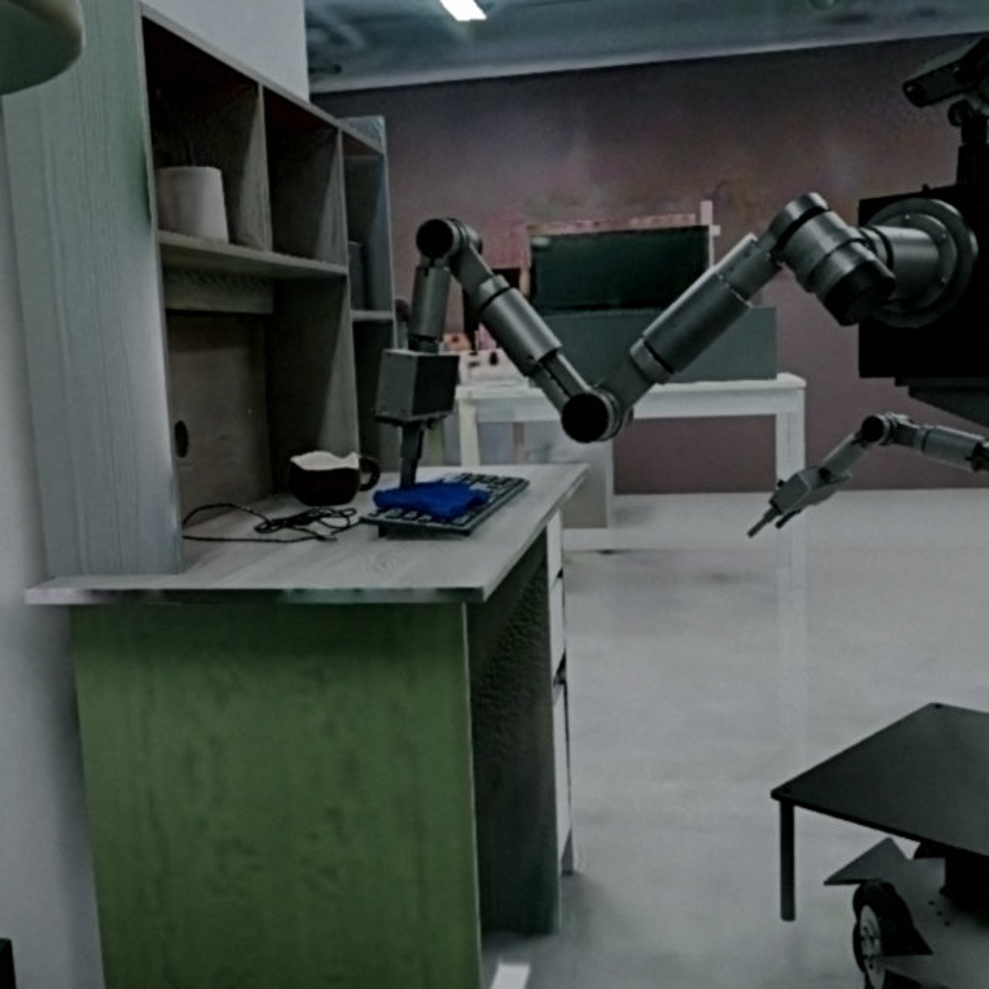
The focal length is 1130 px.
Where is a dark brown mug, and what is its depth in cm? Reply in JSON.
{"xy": [328, 473], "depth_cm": 159.5}
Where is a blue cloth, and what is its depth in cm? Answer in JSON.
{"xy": [427, 502], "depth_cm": 130.5}
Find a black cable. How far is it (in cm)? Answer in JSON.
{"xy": [303, 516], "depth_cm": 139.0}
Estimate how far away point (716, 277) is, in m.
1.287
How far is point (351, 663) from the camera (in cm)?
114.4
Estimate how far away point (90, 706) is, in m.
1.200
